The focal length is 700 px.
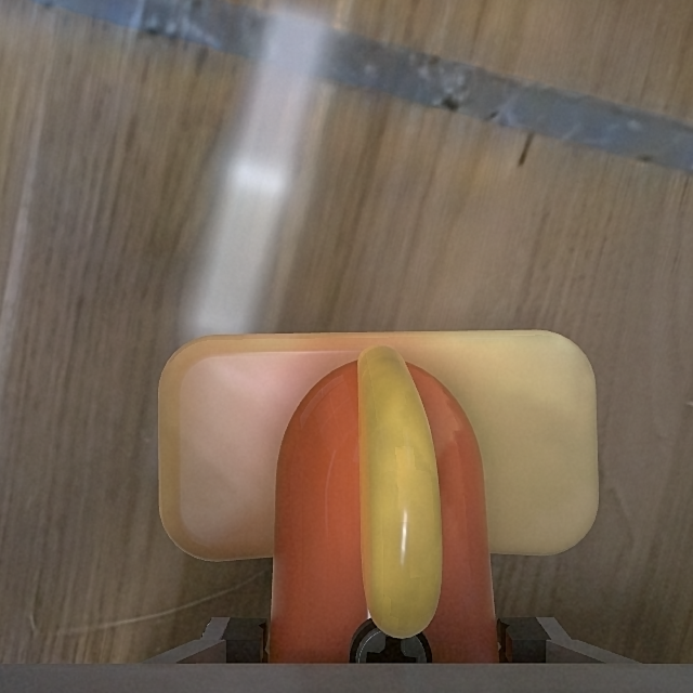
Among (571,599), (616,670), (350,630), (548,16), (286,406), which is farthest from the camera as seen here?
(571,599)

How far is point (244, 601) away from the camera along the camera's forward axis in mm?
303

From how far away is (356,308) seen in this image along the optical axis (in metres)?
0.288

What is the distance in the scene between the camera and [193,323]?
0.949 ft

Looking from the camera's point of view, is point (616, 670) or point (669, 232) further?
point (669, 232)

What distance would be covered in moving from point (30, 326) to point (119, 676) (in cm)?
19.8

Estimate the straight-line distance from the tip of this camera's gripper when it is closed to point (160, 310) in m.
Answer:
0.164

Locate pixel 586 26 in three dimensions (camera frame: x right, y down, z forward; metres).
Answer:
(0.095, -0.126, 0.275)

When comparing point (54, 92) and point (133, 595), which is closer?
point (54, 92)

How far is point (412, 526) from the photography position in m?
0.097

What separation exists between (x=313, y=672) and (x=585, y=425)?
0.090 meters

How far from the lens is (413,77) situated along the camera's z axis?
0.277 m

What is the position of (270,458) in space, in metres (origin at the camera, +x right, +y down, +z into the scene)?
(-0.019, 0.028, 0.173)

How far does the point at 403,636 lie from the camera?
10.7 cm

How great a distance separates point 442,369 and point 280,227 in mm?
133

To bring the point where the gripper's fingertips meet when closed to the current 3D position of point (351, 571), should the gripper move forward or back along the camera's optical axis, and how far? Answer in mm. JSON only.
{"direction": "back", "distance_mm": 34}

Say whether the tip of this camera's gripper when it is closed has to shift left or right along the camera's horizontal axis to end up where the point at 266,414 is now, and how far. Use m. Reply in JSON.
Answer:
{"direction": "left", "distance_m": 0.029}

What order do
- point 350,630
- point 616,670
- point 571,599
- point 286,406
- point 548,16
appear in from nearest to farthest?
1. point 616,670
2. point 350,630
3. point 286,406
4. point 548,16
5. point 571,599

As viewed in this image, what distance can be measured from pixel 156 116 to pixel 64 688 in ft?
0.724

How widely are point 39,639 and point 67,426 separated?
97mm

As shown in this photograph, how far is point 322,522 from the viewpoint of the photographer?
0.156 m

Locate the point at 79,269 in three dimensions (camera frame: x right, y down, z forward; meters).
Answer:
(-0.110, -0.032, 0.287)

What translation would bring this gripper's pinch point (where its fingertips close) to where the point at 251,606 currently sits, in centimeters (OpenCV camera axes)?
(-5.1, 3.5, 11.8)

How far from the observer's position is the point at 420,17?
0.275 metres

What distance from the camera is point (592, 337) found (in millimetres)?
289

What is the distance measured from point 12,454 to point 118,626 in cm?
8.8

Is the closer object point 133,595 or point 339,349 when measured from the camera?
point 339,349
